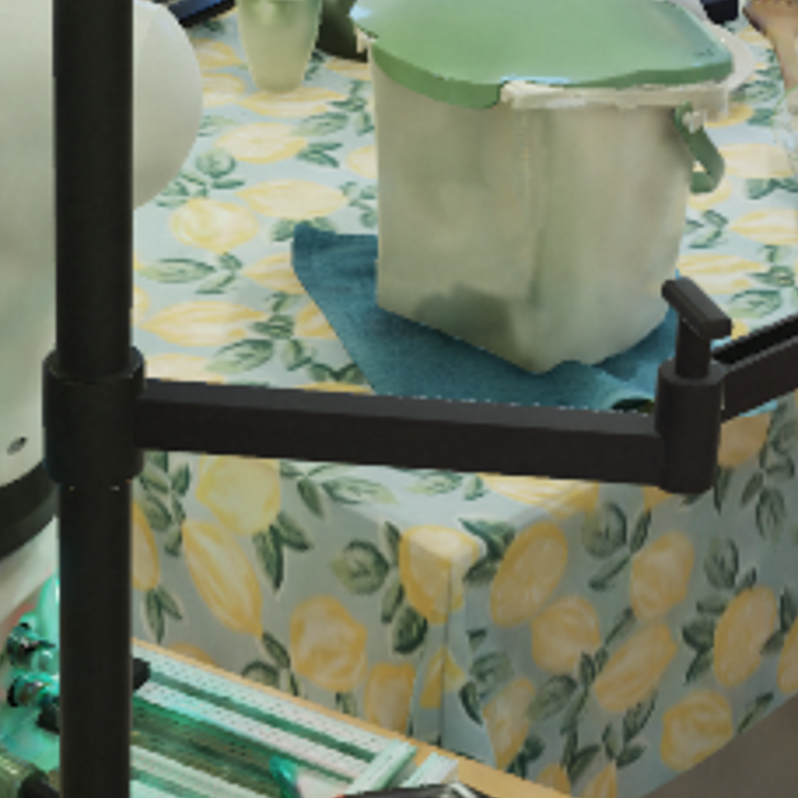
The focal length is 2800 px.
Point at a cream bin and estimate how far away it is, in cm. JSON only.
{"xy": [544, 208], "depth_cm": 194.1}
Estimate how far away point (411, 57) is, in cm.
194.1
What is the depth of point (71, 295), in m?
1.03
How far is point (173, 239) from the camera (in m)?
2.17
